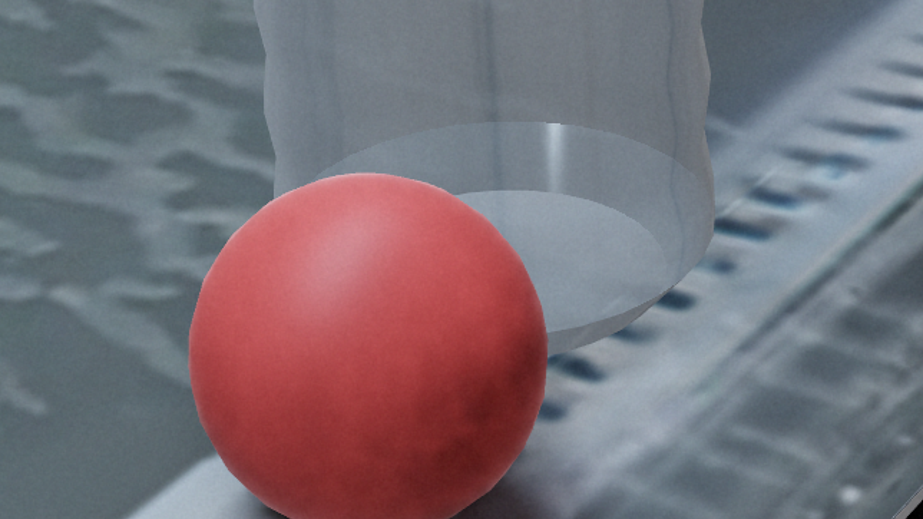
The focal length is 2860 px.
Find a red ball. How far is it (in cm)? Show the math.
Pixel: (357, 284)
Opposite edges: (189, 348), (547, 362)
Span in pixels = sqrt((547 - 189)**2 + (362 - 348)**2) = 358 px
Physical span ~ 4.3 cm
Distance from the camera = focal length * physical span / span in pixels = 2860 * 4.3 / 358 = 34.4 cm
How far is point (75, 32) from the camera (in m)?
0.49
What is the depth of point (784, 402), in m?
0.37
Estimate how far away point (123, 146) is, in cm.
45.3
